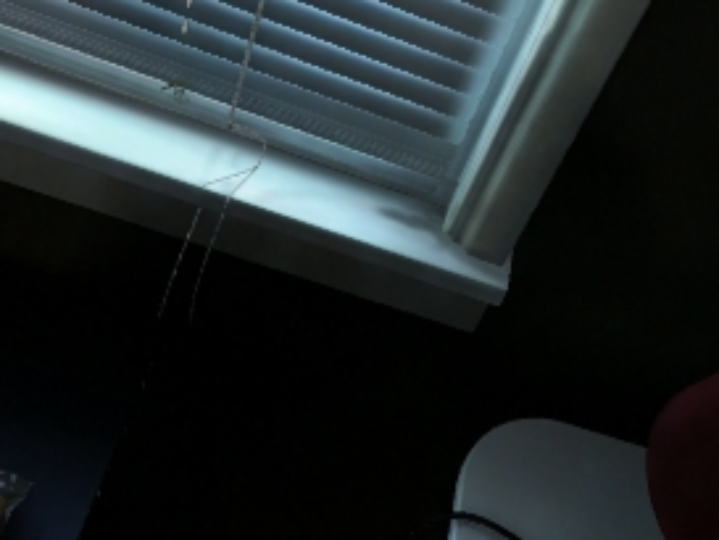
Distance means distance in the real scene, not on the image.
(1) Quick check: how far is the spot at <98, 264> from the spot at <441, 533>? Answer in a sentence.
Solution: Measured point to point, the spot at <98, 264> and the spot at <441, 533> are 460mm apart.
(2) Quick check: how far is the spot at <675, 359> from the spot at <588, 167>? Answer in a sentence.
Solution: Measured point to point, the spot at <675, 359> and the spot at <588, 167> are 219mm apart.
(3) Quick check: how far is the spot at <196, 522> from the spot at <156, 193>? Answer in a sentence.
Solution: Measured point to point, the spot at <196, 522> and the spot at <156, 193> are 516mm apart.
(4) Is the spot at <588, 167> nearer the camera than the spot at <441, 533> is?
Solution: yes
